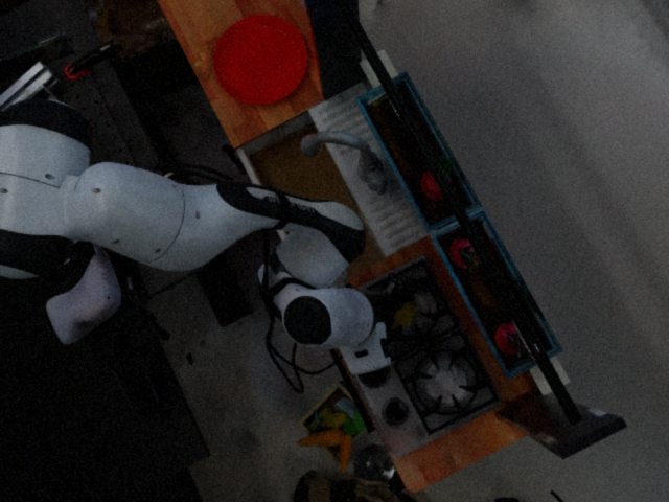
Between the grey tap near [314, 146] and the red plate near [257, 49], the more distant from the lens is the red plate.
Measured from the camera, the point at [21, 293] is 1.4m away.
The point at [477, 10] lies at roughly 2.1m from the camera.
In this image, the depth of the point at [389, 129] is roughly 1.4m.
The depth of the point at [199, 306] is 2.1m.
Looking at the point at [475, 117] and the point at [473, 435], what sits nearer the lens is the point at [473, 435].
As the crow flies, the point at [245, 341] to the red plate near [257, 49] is 0.8m.
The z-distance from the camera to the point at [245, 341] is 2.0m.
